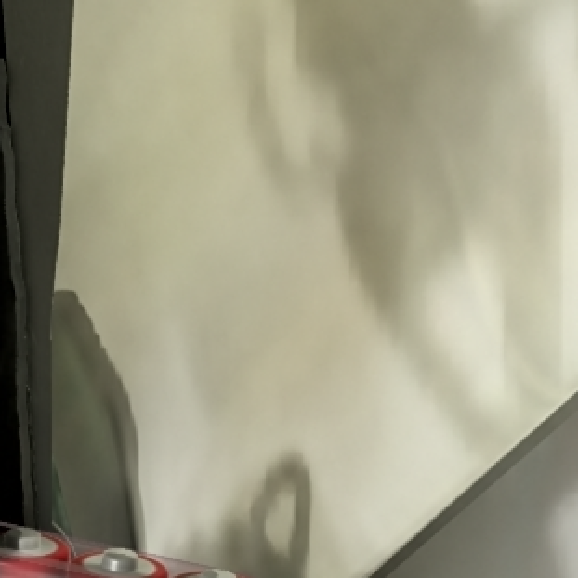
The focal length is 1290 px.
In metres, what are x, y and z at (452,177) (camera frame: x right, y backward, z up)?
(0.044, -0.347, 0.030)

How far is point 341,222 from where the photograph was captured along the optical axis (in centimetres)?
40.3

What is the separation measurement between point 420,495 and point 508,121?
10.3 centimetres

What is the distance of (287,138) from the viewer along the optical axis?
437mm

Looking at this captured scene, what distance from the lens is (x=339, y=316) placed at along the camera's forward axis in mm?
395

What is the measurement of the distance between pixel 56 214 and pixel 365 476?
229 mm

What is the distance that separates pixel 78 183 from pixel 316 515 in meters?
0.20

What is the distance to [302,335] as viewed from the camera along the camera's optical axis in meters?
0.42

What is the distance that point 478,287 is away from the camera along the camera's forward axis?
32.7cm

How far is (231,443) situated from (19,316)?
0.32 m

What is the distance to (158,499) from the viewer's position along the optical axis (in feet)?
1.68

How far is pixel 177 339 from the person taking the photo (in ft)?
1.67

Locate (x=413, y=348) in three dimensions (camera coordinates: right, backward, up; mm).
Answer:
(34, -352, -16)

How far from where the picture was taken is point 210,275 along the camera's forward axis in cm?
48.6

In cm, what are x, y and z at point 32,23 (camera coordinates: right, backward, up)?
(-3.0, -15.2, 3.1)

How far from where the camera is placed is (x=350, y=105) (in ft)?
1.32

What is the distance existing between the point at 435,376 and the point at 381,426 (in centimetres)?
2.9
